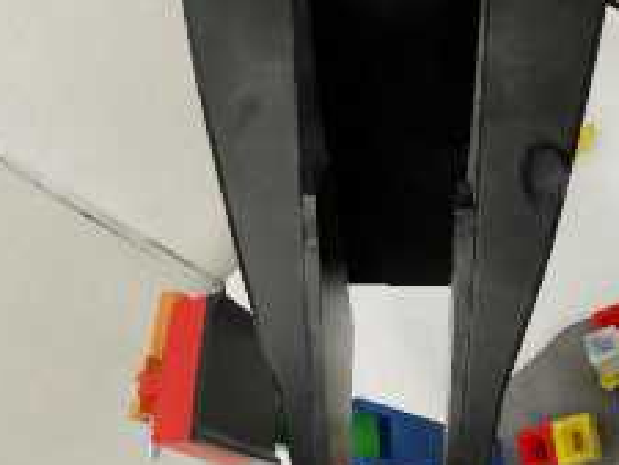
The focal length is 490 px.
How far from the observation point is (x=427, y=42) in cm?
8.6

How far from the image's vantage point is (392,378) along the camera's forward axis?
48.0 cm

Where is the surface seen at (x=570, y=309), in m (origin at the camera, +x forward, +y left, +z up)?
(0.370, -0.218, -0.067)

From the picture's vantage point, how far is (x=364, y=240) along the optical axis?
129 millimetres

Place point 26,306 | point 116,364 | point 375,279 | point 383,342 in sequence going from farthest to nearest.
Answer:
point 116,364, point 26,306, point 383,342, point 375,279

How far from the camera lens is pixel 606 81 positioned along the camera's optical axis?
0.444 m

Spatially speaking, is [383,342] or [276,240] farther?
[383,342]

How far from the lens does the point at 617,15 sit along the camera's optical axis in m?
0.471

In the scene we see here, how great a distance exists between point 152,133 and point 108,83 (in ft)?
0.313

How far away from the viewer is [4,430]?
431 mm

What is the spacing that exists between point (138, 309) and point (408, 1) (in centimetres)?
70.2

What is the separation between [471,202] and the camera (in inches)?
3.01

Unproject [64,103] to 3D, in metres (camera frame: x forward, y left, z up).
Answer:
(0.626, 0.352, 0.176)

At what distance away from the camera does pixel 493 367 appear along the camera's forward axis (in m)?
0.074

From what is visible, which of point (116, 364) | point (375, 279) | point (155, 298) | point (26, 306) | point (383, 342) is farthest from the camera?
point (155, 298)

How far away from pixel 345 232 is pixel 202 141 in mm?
591

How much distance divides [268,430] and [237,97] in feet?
0.493

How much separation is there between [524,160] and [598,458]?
30.8 cm

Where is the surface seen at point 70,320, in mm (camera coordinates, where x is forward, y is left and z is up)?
(597, 321, -111)

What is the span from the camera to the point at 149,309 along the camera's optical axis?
726 millimetres

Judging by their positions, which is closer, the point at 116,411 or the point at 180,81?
the point at 116,411

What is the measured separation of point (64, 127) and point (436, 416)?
61.4 cm
